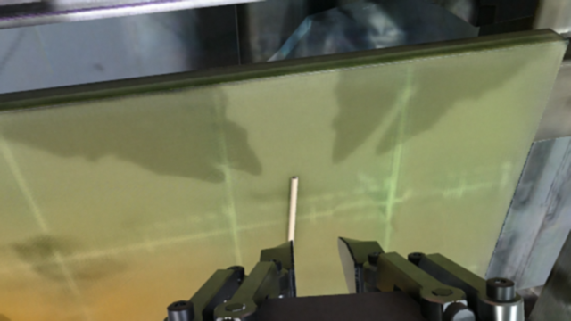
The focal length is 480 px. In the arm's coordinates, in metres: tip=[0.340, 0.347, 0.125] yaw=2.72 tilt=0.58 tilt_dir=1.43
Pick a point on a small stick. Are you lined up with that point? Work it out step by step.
Small stick: at (294, 196)
Going straight down, the gripper lands at: (288, 171)
Gap right in the image: about 0.002 m
Gap up in the image: about -0.017 m
Image right, in the arm's axes = (cos(yaw), sin(yaw)) = (cos(2.72), sin(2.72)) = (-0.912, 0.409)
Image up, in the arm's axes = (-sin(yaw), cos(yaw)) = (-0.409, -0.912)
Move = gap right * image right + gap up * image up = 0.002 * (-0.912, 0.409) + (-0.017) * (-0.409, -0.912) = (0.005, 0.016) m
New position = tip + move = (0.340, 0.347) + (0.005, 0.016) = (0.345, 0.363) m
Distance to move = sqrt(0.005^2 + 0.016^2) = 0.017 m
Lined up (within 0.02 m)? 0.017 < 0.02, so yes
